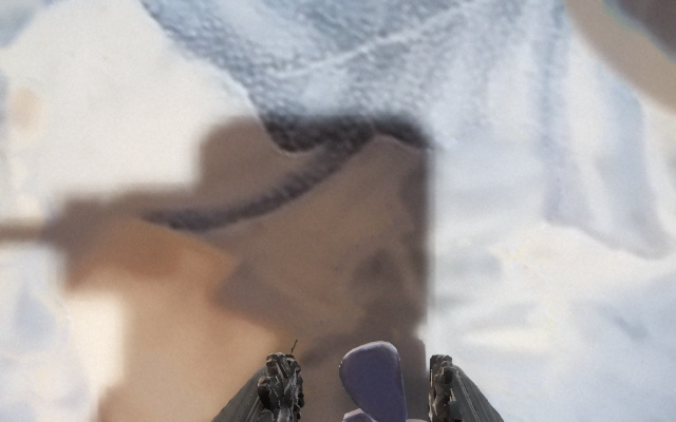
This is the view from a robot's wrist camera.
* **point (443, 403) depth (from camera):** 8.4 centimetres
* **point (368, 400) depth (from camera):** 11.4 centimetres
* **point (270, 379) depth (from camera):** 8.0 centimetres
